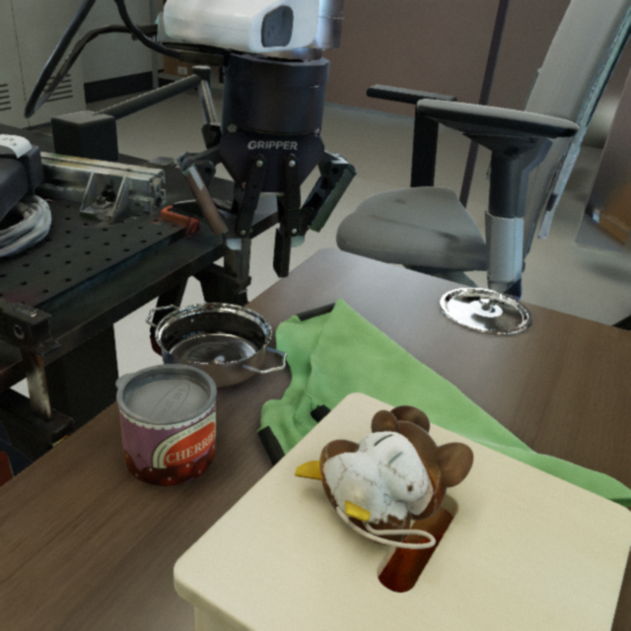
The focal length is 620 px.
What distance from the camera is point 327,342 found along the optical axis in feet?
1.888

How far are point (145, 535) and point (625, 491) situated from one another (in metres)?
0.312

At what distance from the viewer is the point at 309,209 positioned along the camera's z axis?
510 millimetres

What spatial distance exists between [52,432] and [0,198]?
244 mm

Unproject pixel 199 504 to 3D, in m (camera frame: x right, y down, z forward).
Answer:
(-0.077, 0.125, 0.411)

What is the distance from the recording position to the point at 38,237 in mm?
598

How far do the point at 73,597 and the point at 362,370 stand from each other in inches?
11.25

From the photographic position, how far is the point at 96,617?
1.105 feet

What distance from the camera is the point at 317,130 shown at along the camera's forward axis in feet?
1.529

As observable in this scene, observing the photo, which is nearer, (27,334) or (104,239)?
(27,334)

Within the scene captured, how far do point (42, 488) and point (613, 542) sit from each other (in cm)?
34.1

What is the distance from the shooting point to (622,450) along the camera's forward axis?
1.612ft

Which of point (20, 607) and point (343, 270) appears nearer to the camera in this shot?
point (20, 607)

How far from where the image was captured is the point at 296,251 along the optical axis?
248.1 centimetres

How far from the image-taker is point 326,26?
0.402 m

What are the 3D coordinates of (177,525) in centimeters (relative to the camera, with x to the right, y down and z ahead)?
(-8.7, 13.3, 39.5)

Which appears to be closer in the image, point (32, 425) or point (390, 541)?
point (390, 541)
